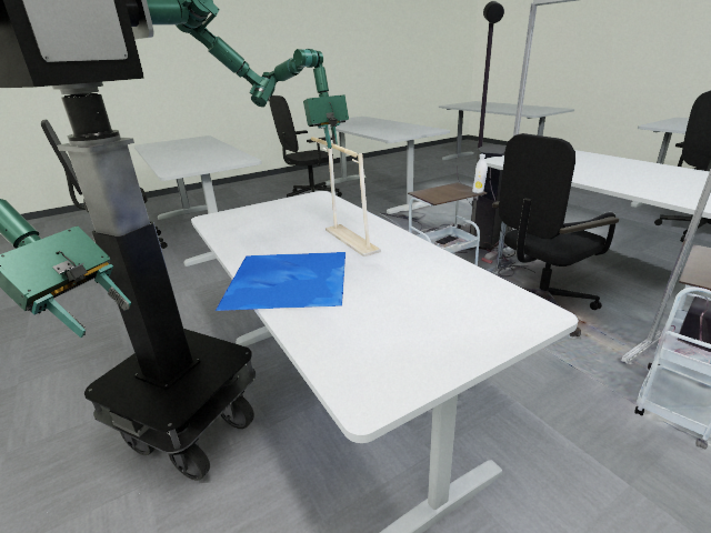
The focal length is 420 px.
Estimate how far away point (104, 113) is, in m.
1.206
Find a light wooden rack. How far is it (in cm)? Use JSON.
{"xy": [344, 237], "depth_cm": 176.1}
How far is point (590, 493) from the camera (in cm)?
149.8
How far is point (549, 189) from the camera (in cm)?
202.2
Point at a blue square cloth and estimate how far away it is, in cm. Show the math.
Pixel: (323, 281)
Edges: (231, 283), (344, 279)
Apparent size = sqrt((344 - 231)^2 + (283 - 279)^2) = 113 px
Real size ≈ 39.8 cm
Depth = focal length * real size / apparent size = 420 * 39.8 / 113 = 147.9 cm
